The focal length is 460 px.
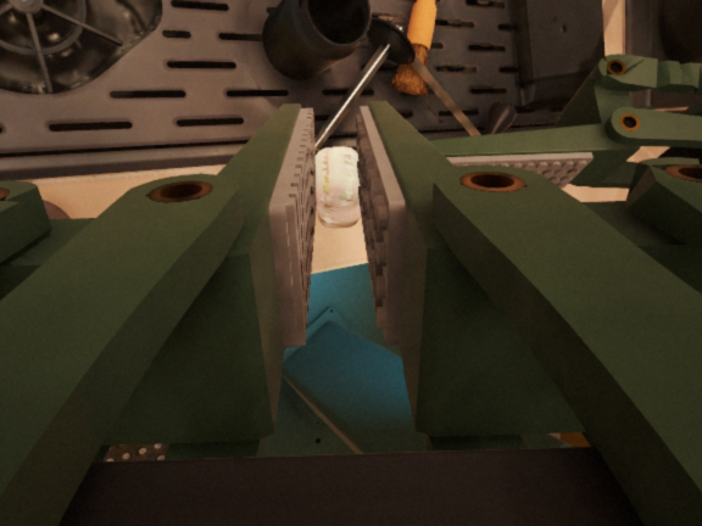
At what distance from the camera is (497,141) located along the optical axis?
0.146m

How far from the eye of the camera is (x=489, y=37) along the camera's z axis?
16.01 inches

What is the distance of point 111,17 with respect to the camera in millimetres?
291

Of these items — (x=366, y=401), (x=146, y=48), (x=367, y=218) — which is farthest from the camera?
(x=366, y=401)

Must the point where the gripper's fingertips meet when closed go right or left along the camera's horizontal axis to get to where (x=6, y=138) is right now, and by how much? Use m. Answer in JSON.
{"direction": "left", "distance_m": 0.190}

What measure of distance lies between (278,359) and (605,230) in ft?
0.132

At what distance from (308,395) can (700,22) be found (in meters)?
0.678

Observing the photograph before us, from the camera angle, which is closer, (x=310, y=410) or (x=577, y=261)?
(x=577, y=261)

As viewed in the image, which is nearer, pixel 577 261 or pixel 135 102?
pixel 577 261

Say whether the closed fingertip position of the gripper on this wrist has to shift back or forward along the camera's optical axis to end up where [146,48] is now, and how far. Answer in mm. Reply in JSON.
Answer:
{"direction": "forward", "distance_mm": 164}

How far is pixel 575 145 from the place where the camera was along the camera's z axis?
14.6 centimetres

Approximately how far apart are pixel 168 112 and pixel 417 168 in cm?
27.3

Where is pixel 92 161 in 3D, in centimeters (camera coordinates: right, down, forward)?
(-15.7, -6.1, 27.3)

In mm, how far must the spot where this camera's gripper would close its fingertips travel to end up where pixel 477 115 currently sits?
332

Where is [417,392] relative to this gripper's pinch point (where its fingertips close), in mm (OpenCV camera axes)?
(11, 42, -66)

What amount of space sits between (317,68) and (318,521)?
1.014 ft

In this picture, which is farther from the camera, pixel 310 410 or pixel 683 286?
pixel 310 410

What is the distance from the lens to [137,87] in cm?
28.1

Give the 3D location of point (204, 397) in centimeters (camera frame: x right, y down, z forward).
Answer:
(-1.6, 1.4, 4.9)

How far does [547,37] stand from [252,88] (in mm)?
273

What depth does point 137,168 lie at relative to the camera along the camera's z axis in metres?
0.285

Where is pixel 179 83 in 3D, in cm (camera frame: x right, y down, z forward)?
(-11.0, -11.5, 29.2)

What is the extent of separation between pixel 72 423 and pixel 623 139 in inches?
6.36

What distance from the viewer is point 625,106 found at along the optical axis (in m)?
0.150

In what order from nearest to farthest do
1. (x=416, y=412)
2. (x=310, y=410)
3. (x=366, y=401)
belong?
(x=416, y=412) → (x=366, y=401) → (x=310, y=410)

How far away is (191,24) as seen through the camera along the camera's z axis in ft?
0.956

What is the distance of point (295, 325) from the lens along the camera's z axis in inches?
2.48
